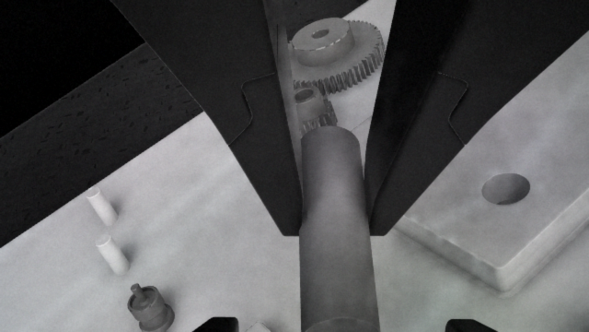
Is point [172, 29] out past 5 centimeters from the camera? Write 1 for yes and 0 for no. 1
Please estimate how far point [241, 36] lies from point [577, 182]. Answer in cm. Somewhere around 18.5 centimeters.
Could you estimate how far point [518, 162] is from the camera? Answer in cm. That's 26.0 centimeters.
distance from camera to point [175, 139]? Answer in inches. It's about 15.0 inches away.
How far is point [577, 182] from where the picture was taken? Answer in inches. 9.6 inches.
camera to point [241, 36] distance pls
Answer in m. Looks like 0.094 meters.
